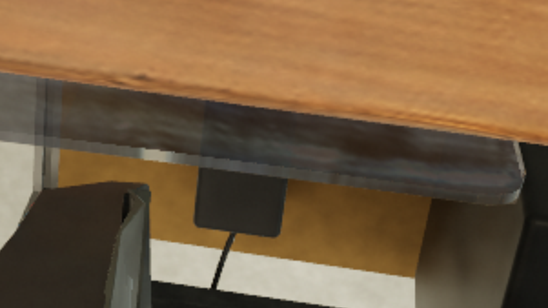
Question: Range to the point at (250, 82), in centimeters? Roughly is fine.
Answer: 31cm

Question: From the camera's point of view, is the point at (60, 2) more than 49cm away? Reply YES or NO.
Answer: NO

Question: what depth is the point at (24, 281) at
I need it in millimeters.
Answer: 127mm

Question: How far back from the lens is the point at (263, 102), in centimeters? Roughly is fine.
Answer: 31cm

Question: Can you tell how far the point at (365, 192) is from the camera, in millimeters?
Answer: 910mm

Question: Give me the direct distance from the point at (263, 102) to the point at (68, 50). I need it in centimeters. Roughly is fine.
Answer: 5cm

